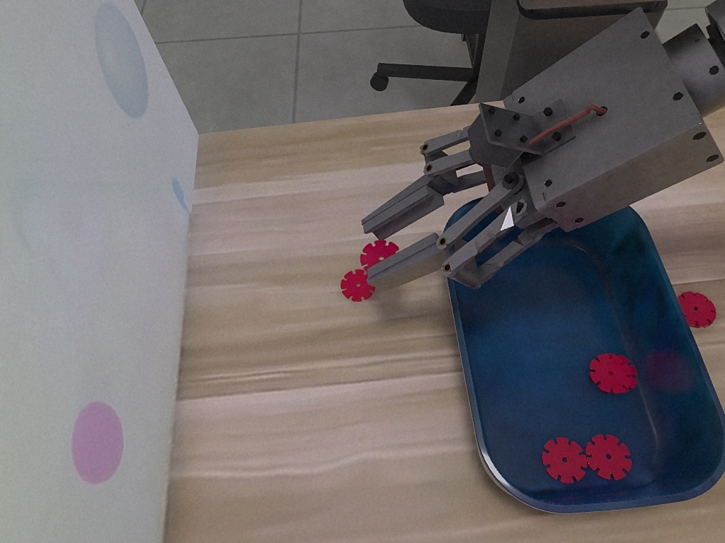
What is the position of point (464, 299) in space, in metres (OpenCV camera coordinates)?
(0.090, 0.025, 0.445)

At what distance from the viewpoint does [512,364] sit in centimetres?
41.5

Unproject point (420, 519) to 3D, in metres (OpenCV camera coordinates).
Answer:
(0.042, 0.182, 0.369)

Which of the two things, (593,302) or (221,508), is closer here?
(221,508)

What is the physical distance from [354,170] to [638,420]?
13.47 inches

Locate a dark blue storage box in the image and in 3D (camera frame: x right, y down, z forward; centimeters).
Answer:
(602, 301), at (20.8, 2.6, 43.7)

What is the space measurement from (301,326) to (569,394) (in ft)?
0.752

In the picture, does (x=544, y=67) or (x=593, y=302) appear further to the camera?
(x=544, y=67)

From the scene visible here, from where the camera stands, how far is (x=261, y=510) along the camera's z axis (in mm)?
378

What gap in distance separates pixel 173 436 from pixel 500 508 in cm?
26.0

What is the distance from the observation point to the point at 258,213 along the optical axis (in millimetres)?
507

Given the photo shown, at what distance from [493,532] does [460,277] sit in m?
0.196

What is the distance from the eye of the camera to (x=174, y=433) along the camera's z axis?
1.340ft

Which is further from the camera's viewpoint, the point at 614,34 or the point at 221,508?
the point at 221,508

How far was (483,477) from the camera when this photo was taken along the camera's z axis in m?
0.379

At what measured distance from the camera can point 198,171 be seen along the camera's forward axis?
1.766 feet

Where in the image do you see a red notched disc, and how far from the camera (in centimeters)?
[563, 470], 37.2 centimeters

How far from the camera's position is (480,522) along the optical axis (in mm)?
366

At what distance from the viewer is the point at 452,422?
0.400m
